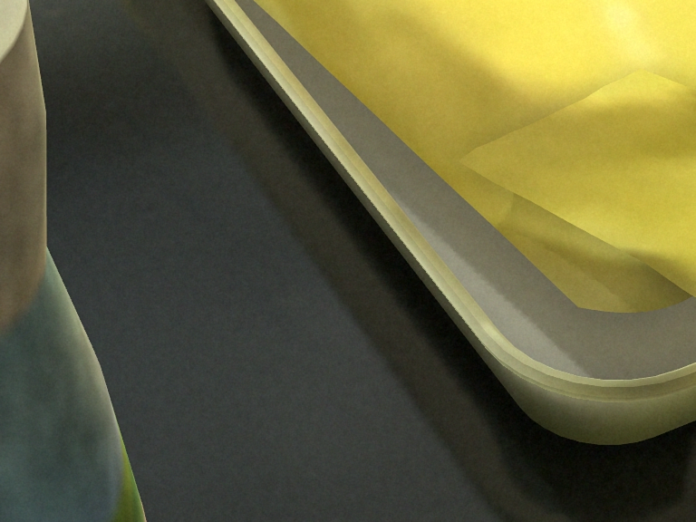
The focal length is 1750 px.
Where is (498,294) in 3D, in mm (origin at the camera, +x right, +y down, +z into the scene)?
(32, 7, 367)

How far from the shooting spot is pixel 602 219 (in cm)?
34.0

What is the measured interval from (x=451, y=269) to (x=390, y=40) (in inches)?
2.03

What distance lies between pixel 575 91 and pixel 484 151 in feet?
0.072

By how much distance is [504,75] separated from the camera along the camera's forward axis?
36.2 cm

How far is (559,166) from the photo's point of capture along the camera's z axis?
349mm

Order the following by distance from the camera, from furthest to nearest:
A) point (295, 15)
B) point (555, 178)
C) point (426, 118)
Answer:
1. point (295, 15)
2. point (426, 118)
3. point (555, 178)

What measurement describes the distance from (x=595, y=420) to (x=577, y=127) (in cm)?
6.1

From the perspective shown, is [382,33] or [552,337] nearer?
[552,337]

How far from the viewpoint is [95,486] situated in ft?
0.776

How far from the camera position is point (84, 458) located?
0.233m

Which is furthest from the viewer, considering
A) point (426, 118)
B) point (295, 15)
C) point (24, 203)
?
point (295, 15)

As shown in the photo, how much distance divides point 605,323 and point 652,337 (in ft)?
0.033

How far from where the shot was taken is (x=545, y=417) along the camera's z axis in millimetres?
335

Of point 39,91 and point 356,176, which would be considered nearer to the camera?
point 39,91

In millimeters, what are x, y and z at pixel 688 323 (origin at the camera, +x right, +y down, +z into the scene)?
(69, 13, 357)

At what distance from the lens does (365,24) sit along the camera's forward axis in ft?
1.260

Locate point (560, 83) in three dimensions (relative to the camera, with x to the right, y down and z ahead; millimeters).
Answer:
(43, -36, 356)

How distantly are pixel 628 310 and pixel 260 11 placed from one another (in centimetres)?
15.6

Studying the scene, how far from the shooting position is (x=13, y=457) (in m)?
0.223

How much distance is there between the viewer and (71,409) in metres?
0.230

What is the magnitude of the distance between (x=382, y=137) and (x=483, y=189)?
55 millimetres

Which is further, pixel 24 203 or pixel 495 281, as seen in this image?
pixel 495 281
